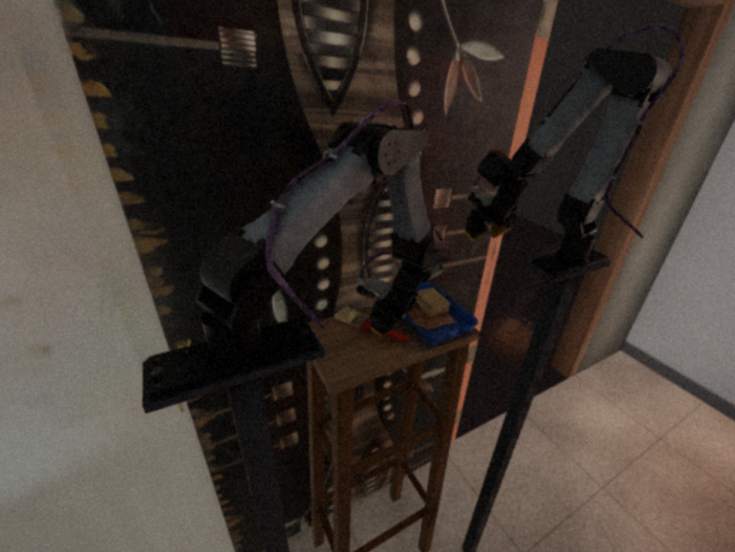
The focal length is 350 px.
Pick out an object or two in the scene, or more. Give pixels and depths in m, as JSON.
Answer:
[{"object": "blue plastic tray", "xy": [465, 320], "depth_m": 0.928}, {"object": "wooden sanding block", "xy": [438, 306], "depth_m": 0.940}]

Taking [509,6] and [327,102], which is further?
[509,6]

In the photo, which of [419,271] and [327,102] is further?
[327,102]

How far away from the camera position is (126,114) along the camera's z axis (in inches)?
26.74

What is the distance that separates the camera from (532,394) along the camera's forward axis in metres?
0.973

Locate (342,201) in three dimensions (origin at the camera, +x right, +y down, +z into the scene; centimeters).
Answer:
(-3.3, -10.5, 50.4)

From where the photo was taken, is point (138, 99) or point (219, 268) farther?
point (138, 99)

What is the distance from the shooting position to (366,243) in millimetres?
1018

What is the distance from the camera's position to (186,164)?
75.1 centimetres

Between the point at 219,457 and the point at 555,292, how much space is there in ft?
3.605

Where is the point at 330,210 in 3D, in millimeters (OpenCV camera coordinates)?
(-49, -89, 493)

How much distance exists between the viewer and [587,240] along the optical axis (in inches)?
28.40

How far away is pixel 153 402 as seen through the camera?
0.422 metres

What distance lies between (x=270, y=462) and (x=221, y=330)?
0.280 meters

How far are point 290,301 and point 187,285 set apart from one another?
24.6 centimetres

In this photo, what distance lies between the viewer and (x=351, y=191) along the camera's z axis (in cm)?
50.9

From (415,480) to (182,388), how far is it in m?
1.260

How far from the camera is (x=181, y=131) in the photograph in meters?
0.723
